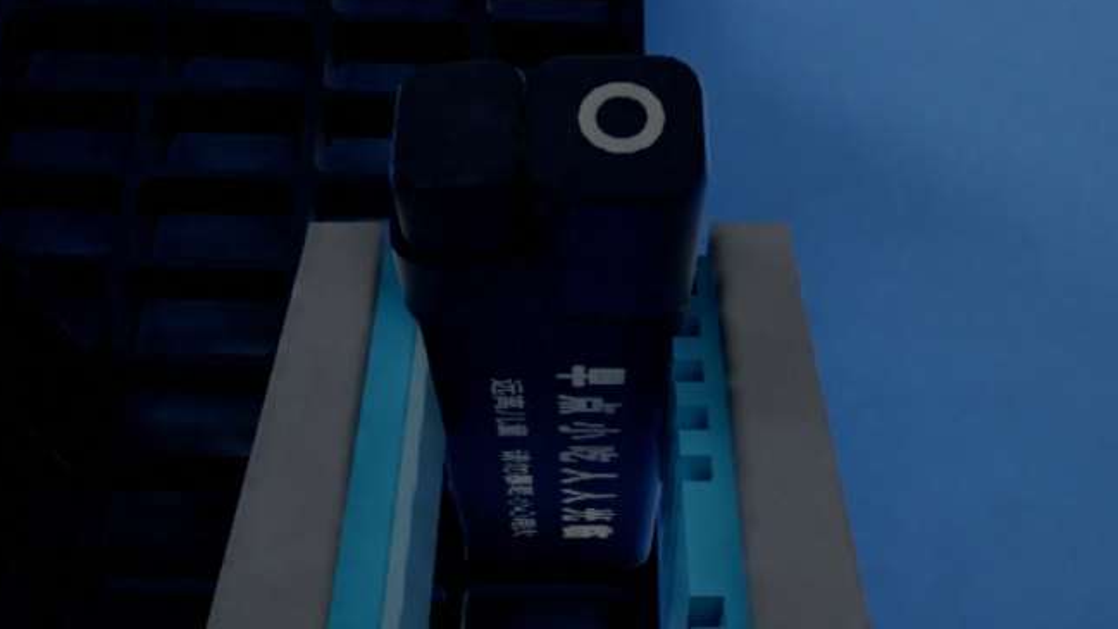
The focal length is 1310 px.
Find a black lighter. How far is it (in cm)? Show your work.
Position in the image: (567, 302)
Edge pixels: (408, 311), (686, 311)
Apparent span = 686 − 408 = 278 px
Physical span ≈ 1.9 cm
Distance = focal length × physical span / apparent span = 1310 × 1.9 / 278 = 9.0 cm
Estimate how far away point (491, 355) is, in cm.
9.5
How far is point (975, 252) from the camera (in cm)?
18.0
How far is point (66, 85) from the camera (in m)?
0.168
